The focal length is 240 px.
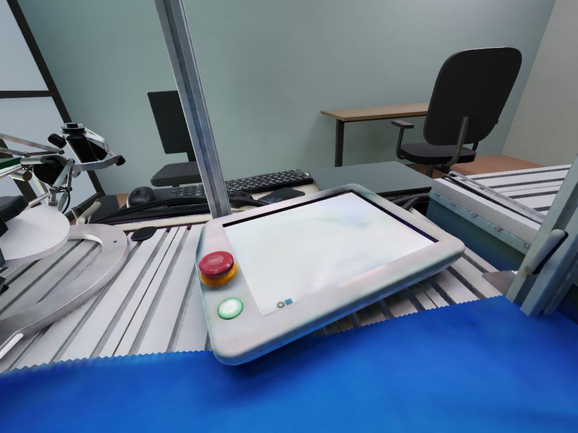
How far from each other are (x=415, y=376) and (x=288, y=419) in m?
0.117

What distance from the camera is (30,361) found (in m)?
0.252

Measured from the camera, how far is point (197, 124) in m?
0.356

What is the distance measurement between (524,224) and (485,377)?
0.192m

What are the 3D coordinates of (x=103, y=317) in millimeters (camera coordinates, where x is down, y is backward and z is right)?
(124, -296, -227)

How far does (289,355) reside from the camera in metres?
0.240

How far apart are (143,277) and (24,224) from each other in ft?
0.508

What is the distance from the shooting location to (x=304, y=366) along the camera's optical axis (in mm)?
230

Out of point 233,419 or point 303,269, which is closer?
point 233,419

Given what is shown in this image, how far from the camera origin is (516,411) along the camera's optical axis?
0.188m

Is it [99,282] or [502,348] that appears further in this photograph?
[99,282]

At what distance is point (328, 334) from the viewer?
0.849 ft

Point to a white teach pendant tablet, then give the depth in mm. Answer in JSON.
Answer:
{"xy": [262, 260], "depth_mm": 310}

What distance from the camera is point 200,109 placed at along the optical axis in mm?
340

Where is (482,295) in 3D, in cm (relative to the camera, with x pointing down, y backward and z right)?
(9.6, -29.5, 23.6)

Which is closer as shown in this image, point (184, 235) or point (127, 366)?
point (127, 366)

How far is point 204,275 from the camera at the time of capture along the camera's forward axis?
26.3 centimetres

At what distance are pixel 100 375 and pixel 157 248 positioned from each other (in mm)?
241
